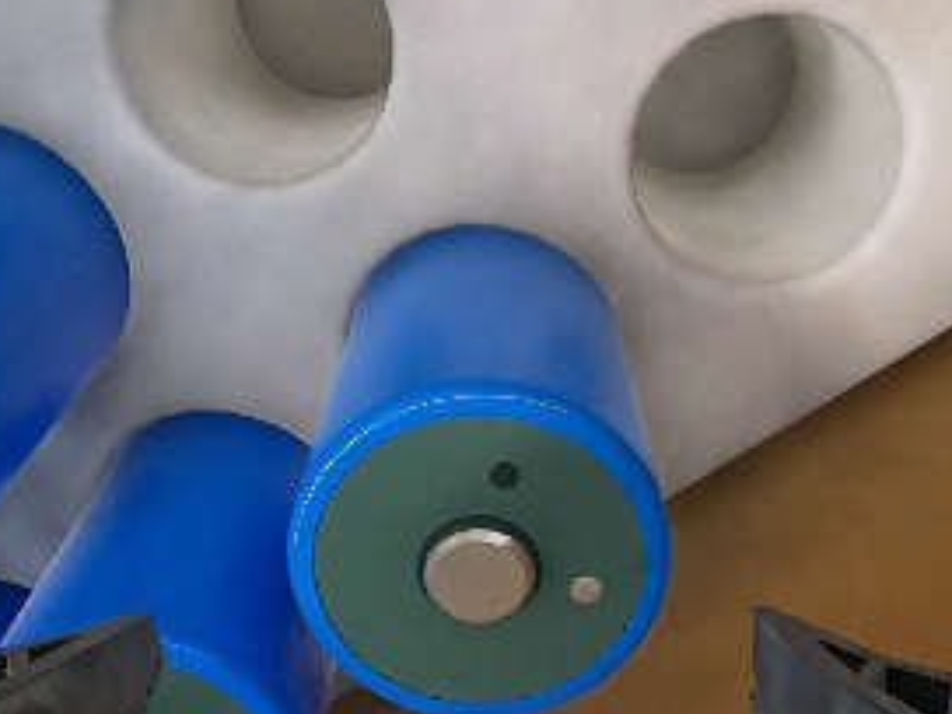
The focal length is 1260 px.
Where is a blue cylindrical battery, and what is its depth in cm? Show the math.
Pixel: (456, 383)
Edges: (319, 423), (671, 535)
Span in pixels = sqrt((671 - 319)**2 + (535 - 423)**2) = 369 px
Actual span ~ 3.8 cm
Depth = focal length * actual span / span in pixels = 1260 * 3.8 / 369 = 13.0 cm
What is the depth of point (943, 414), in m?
0.167
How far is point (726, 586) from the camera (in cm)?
16.7
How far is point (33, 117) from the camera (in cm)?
17.0
